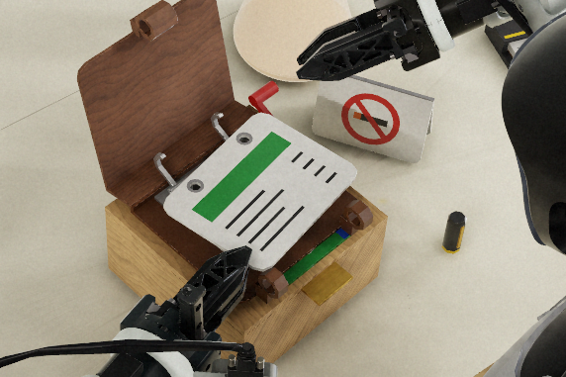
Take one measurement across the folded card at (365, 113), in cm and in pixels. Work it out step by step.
Real span ≈ 9.4 cm
Opposite edges: (316, 99), (430, 132)
Apparent span = √((430 − 316)² + (132 − 99)²) = 119 px
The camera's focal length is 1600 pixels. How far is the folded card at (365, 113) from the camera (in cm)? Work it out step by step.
Distance = focal length × real span ÷ apparent span = 1600 × 9.4 ÷ 119 = 126.4 cm
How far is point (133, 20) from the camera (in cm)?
109.5
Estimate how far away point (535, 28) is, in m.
1.119
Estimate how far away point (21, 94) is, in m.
1.308
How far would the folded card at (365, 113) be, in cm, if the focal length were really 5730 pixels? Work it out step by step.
Distance = focal length × real span ÷ apparent span = 5730 × 9.4 ÷ 119 = 452.6 cm
